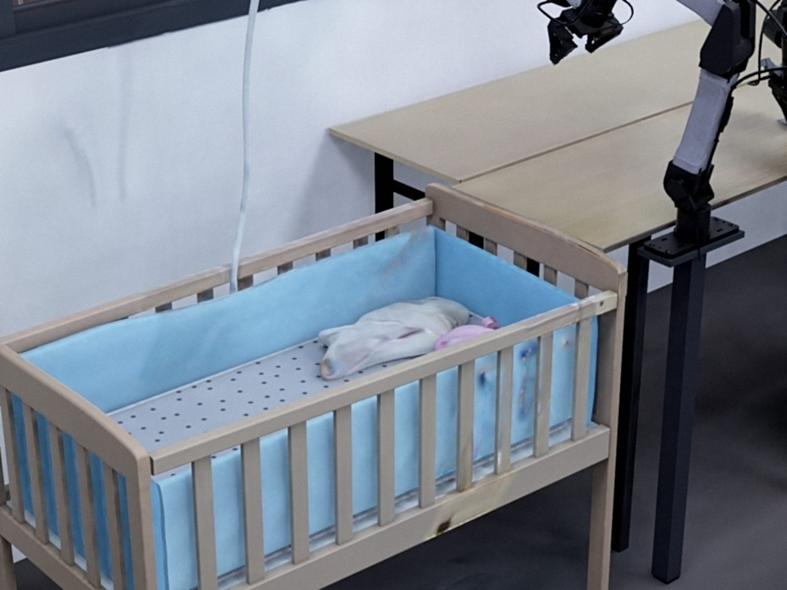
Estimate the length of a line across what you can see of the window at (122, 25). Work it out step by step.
Physical size: about 6.0 cm
Opposite edges: (119, 11), (127, 42)
Size in the image = sqrt((127 - 119)^2 + (42 - 11)^2) = 32 px
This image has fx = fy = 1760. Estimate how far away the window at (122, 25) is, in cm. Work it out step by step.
Distance = focal length * physical size / size in the image = 1760 * 6.0 / 32 = 330.0 cm
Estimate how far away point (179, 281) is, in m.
3.179
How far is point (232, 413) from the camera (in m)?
3.101
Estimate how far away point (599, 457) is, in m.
3.293
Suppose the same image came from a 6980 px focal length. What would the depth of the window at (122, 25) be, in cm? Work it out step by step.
Distance = focal length * physical size / size in the image = 6980 * 6.0 / 32 = 1308.8 cm
